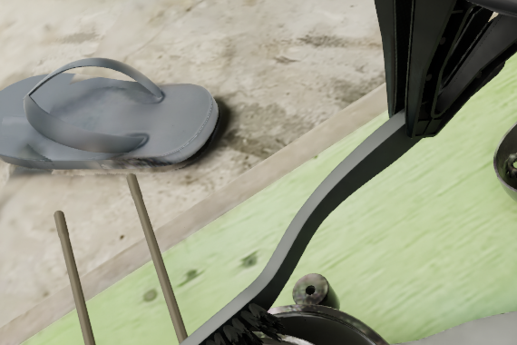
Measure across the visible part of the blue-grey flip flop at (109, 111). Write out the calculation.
Physical size ~ 9.9 cm
Endpoints: (109, 59), (109, 168)
Size in the image = 168 - 59 = 109 px
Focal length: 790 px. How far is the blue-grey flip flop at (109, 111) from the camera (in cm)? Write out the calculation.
Depth = focal length * physical size / size in the image = 790 * 9.9 / 109 = 71.8 cm
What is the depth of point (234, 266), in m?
0.420
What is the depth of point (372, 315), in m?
0.379
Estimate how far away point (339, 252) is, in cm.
40.5
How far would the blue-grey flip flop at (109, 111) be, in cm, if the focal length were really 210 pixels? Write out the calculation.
Depth = focal length * physical size / size in the image = 210 * 9.9 / 109 = 19.1 cm
